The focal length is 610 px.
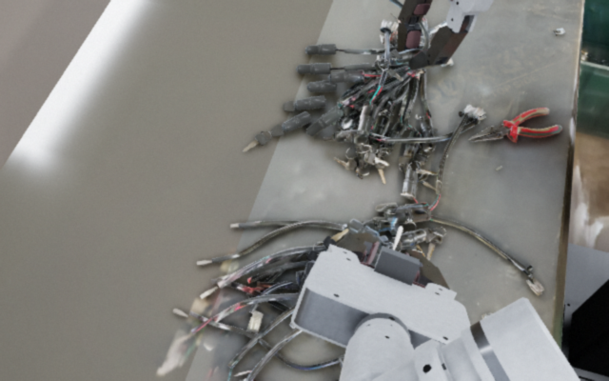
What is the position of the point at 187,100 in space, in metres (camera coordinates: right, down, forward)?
(-0.228, -0.176, 1.197)

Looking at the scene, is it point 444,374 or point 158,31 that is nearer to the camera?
point 444,374

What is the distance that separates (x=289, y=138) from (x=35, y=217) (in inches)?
18.56

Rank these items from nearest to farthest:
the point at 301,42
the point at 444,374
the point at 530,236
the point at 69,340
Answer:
1. the point at 444,374
2. the point at 69,340
3. the point at 530,236
4. the point at 301,42

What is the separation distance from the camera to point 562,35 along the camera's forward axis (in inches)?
50.01

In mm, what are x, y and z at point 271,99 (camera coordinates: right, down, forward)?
(-64, -178, 1195)

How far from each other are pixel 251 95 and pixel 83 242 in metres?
0.418

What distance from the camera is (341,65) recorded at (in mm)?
1238

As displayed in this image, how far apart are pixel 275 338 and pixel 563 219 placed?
0.533 meters

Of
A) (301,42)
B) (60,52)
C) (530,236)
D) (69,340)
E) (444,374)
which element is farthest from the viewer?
(60,52)

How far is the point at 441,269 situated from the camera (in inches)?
39.68

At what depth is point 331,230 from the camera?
1048 millimetres

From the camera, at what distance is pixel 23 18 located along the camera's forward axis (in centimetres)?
243.4

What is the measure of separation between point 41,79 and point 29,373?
1606 mm

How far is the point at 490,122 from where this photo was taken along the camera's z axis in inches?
45.64

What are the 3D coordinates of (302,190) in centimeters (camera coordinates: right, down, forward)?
(-0.4, 0.1, 108.8)

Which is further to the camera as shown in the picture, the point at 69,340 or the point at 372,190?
the point at 372,190

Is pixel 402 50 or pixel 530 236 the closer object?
pixel 530 236

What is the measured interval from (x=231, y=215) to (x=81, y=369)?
33.9cm

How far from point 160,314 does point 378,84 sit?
0.574 meters

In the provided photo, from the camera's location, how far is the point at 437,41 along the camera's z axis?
1.024m

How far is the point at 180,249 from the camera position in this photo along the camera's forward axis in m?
1.033

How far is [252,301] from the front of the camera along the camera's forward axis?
0.950 metres
